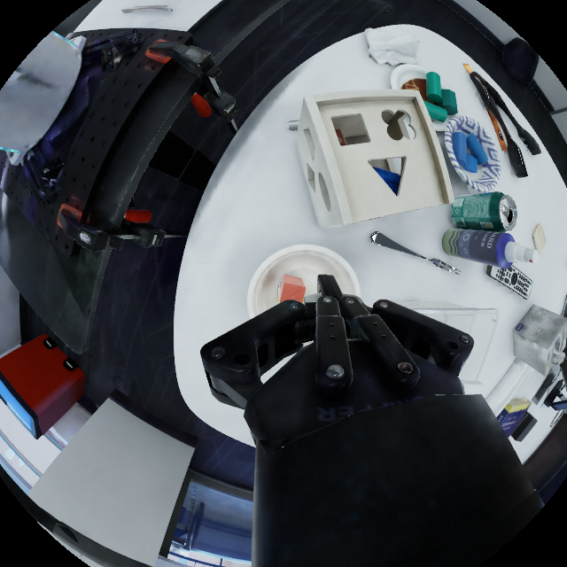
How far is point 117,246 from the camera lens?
7.42 inches

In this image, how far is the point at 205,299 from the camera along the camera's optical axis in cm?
37.1

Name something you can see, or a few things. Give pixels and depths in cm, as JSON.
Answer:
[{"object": "patterned paper bowl", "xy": [486, 173], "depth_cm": 30.4}, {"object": "crumpled tissue", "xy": [407, 52], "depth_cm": 25.2}, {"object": "red box", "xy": [48, 371], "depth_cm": 99.5}, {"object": "wooden toy box", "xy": [333, 170], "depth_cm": 19.7}]

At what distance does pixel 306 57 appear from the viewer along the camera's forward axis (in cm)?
86.0

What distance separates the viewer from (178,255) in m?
1.098

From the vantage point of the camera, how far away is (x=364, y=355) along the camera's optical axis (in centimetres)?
8.7

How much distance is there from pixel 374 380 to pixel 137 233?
11.20 inches

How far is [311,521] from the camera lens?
26 millimetres

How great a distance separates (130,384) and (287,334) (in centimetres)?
169.8

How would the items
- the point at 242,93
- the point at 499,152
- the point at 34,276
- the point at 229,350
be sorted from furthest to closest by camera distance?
the point at 242,93 > the point at 499,152 > the point at 34,276 > the point at 229,350

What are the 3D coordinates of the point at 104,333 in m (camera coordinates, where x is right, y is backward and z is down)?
(-1.147, -1.194, 0.322)

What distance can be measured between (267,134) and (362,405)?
0.370 m

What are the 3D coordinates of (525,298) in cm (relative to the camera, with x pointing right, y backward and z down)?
(59.0, -35.8, 3.6)

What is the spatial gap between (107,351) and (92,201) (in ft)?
4.929

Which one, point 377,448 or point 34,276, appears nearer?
point 377,448

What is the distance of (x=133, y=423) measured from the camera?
45.11 inches

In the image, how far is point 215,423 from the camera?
43.2cm

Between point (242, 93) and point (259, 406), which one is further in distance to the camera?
point (242, 93)
